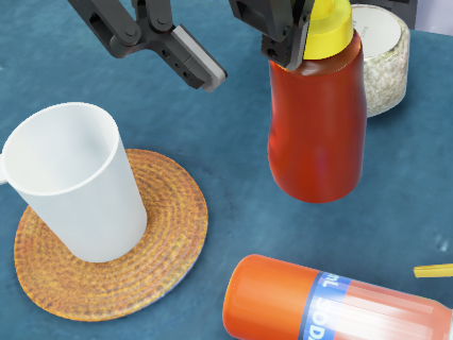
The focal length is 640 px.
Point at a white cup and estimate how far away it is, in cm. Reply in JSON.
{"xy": [110, 210], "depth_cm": 44.4}
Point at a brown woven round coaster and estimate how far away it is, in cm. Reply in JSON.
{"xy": [51, 272], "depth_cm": 49.0}
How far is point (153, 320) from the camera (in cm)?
46.3
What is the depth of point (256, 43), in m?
0.627
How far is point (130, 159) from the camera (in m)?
0.549
